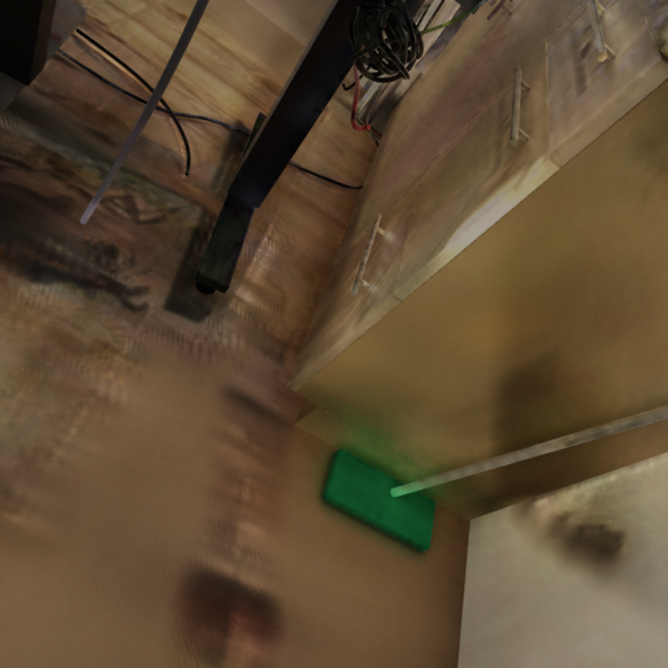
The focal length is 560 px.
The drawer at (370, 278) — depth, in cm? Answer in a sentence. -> From the viewpoint of this photo, the drawer at (370, 278) is 97 cm away.
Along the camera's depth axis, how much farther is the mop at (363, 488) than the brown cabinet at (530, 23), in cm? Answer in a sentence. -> Taking the brown cabinet at (530, 23) as the reference, the mop at (363, 488) is farther away by 15 cm.
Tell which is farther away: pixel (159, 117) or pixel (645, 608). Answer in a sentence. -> Of pixel (159, 117) and pixel (645, 608), the one sitting further away is pixel (159, 117).
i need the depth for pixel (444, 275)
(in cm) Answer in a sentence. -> Pixel (444, 275) has a depth from the camera of 77 cm.
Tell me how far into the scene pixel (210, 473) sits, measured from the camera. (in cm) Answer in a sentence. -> From the look of it, pixel (210, 473) is 100 cm from the camera.
